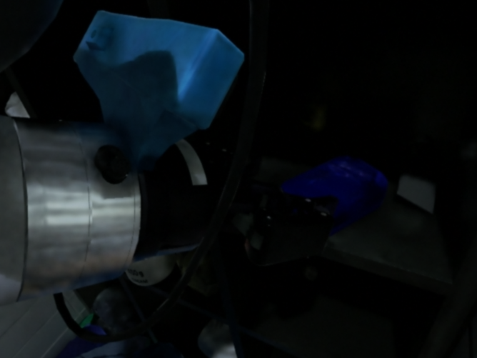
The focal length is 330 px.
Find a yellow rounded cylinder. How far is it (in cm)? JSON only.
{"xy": [307, 106], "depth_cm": 41.0}
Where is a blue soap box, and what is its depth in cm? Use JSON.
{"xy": [344, 224], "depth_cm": 32.5}
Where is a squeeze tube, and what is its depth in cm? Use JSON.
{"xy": [423, 168], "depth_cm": 35.9}
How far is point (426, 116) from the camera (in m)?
0.40
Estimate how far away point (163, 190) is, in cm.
17.4
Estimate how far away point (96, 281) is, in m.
0.17
